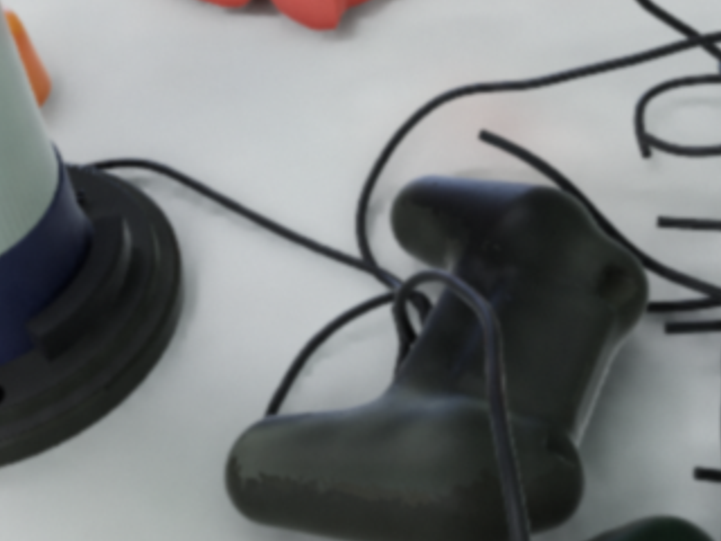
Need depth of the spot at pixel (336, 251) from the camera. Answer in m.
Answer: 0.464 m
Say the depth of the spot at pixel (431, 179). Answer in m.
Answer: 0.440 m
Camera-to-spot at pixel (183, 264) range in m?
Answer: 0.471 m
I'd like the distance from the camera to the spot at pixel (116, 382). Answer in m.
Answer: 0.418 m
What depth would a depth sensor at the camera report for the spot at pixel (37, 194) in m?
Answer: 0.401 m
If I'm looking through this camera, how far away is the spot at pixel (505, 185) in m?
Answer: 0.411 m
